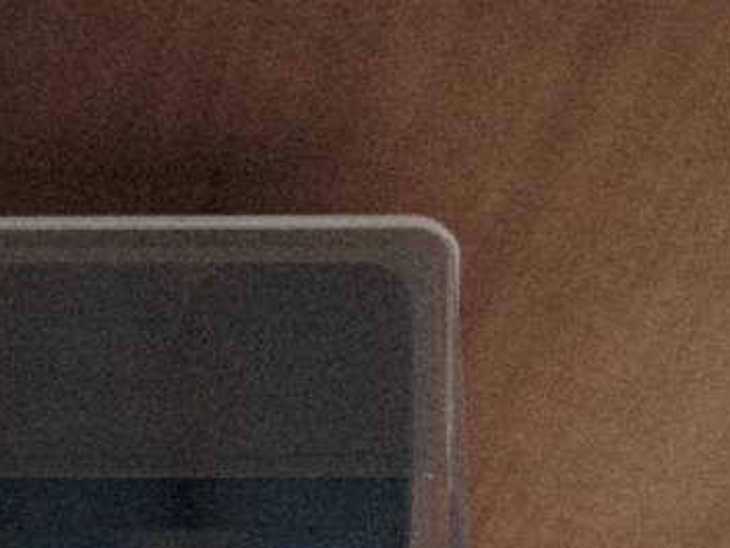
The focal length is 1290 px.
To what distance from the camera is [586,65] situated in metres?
0.11

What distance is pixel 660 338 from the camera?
5.10 inches

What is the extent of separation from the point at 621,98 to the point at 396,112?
0.02m

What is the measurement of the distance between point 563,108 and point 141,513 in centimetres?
5.0

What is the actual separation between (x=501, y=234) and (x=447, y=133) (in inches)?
0.50

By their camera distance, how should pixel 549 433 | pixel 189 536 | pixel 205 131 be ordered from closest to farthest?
pixel 189 536 < pixel 205 131 < pixel 549 433

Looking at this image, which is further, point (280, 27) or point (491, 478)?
point (491, 478)

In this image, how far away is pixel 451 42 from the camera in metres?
0.11

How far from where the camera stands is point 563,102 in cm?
11.2

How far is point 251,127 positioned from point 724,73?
0.135 feet

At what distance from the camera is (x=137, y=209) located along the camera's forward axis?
0.12 metres

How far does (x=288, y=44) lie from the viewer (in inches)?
4.28

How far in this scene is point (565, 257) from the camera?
0.403 ft

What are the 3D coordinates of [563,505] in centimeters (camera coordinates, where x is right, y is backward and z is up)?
(2.3, -14.7, -2.7)

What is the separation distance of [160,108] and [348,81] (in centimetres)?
1.7

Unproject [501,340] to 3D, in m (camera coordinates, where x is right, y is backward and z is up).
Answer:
(0.014, -0.130, -0.007)

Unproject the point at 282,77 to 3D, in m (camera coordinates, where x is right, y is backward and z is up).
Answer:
(-0.007, -0.111, 0.017)

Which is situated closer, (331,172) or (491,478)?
(331,172)

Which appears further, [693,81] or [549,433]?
[549,433]

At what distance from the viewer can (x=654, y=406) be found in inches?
5.35

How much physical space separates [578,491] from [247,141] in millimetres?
58

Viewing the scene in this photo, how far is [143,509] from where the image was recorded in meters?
0.09

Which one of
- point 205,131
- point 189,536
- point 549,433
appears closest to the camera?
point 189,536
